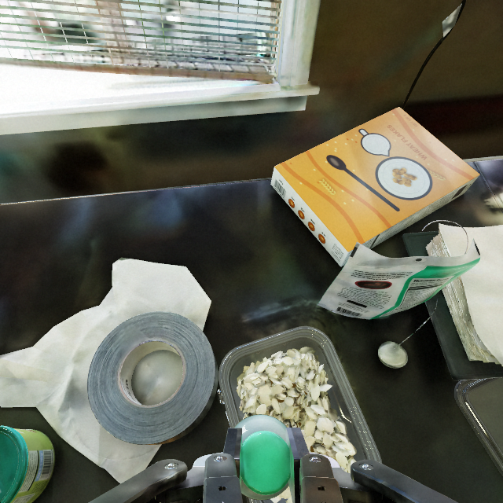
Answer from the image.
Width of the orange box please. 201 mm
Need the farther of the orange box and the gray tape roll from the camera. the orange box
